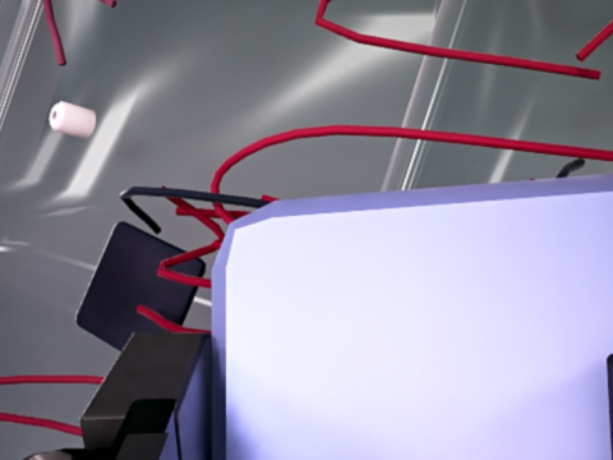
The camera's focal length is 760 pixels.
Q: Could you check which is nearer to the camera, point (405, 134) or point (376, 376)? Format: JSON
A: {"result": "point (376, 376)"}
Q: Could you check which is nearer to the camera, point (171, 263) or point (498, 230)? Format: JSON
A: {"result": "point (498, 230)"}
Q: Could you check which is nearer to the camera, point (285, 340) or point (107, 283)? Format: JSON
A: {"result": "point (285, 340)"}
Q: How far back from the lens is point (86, 317)? (in inches) Roughly is fine. Format: JSON
A: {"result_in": 7}
